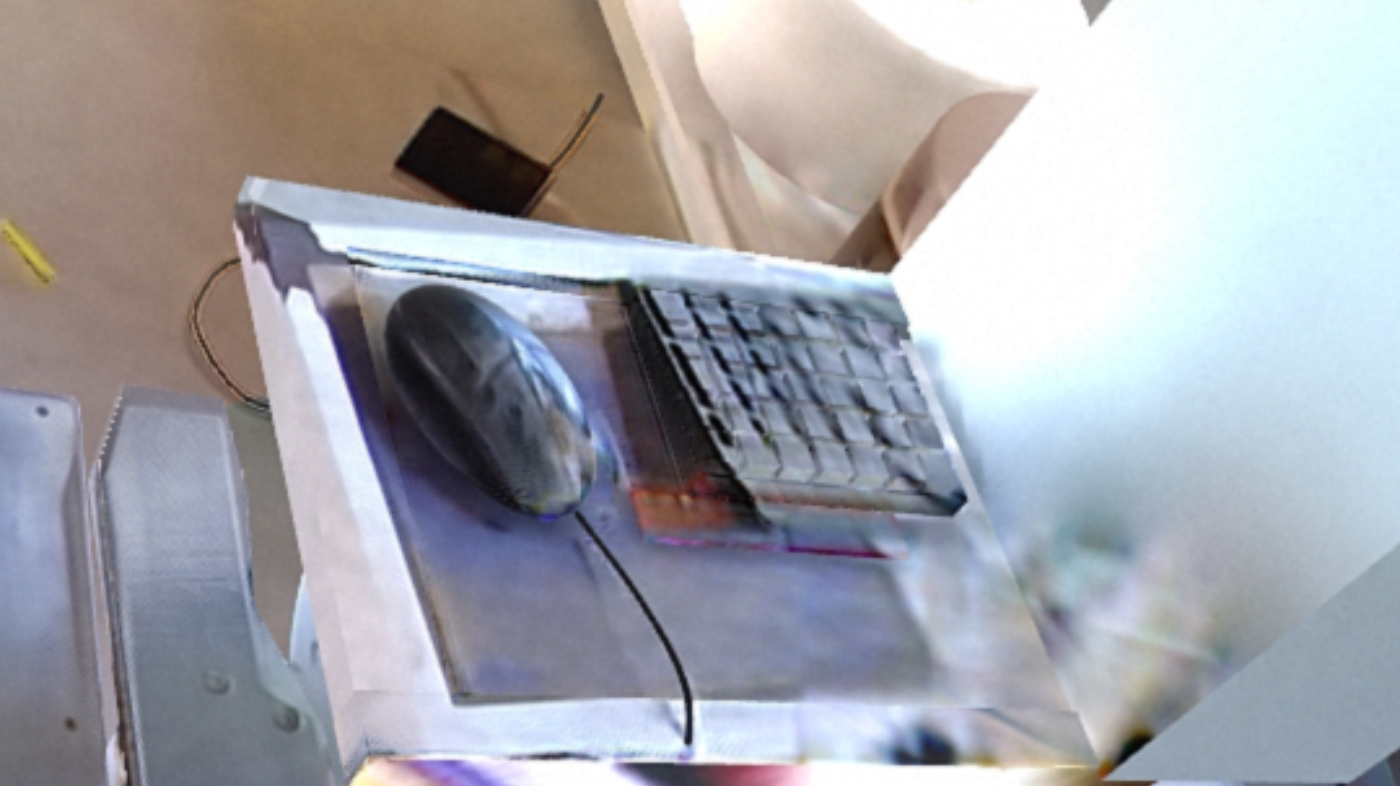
Operator: Tell me the width of the black computer mouse at <543, 468> in the real world.
Robot: 56 mm.
Operator: How big is the black computer mouse at <543, 468> along its longest side?
Robot: 106 mm.
Operator: Need depth of the black computer mouse at <543, 468> from the camera.
Robot: 747 mm.
Operator: From the camera, how far is the small keyboard?
Robot: 829 mm.
